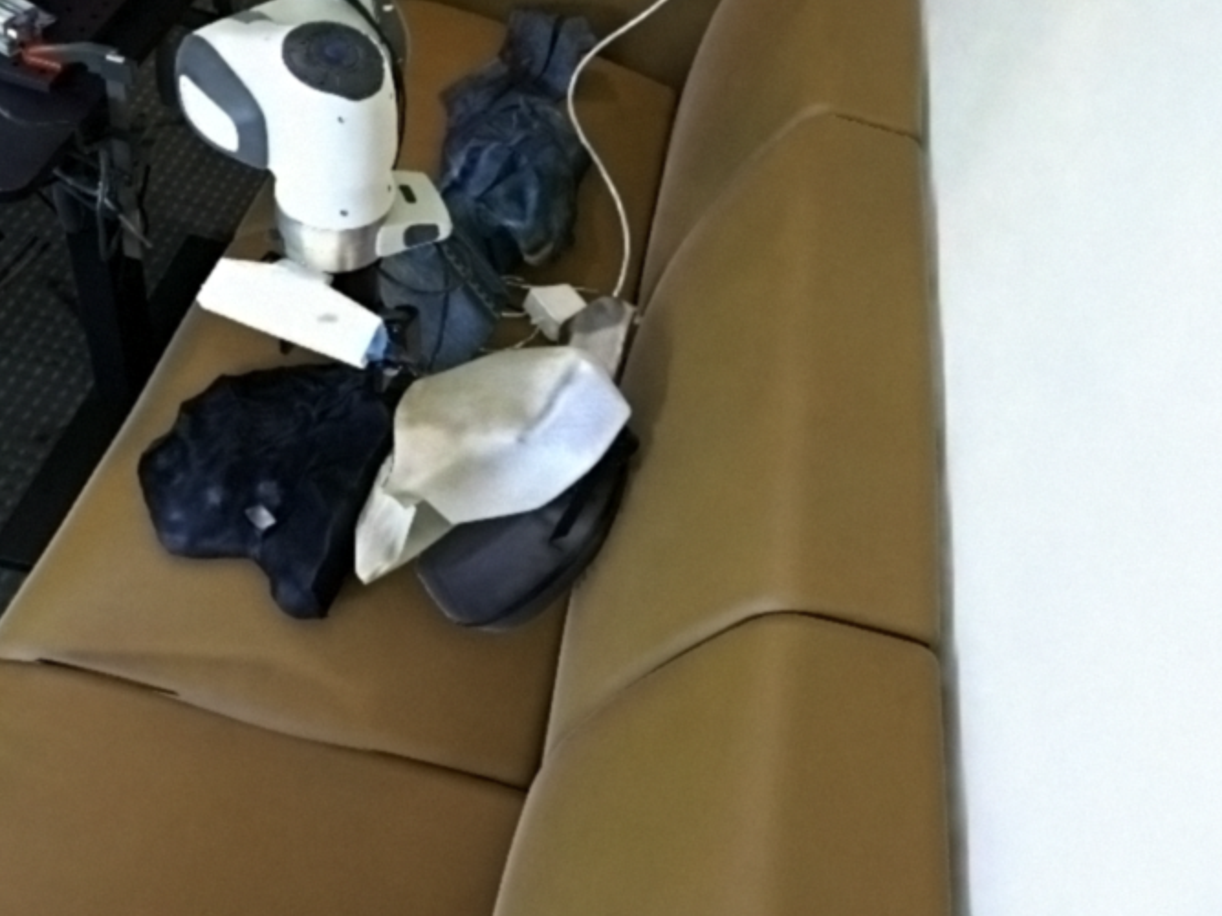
1. how long is the white cloth near (460, 444)
In cm, please.
25.2 centimetres
2. For this image, determine the depth of the white cloth near (460, 444). In cm, please.
99.4 centimetres
3. How far are the dark navy cloth near (297, 418) and the white cloth near (460, 444) from each other? In cm, please.
25.0 centimetres
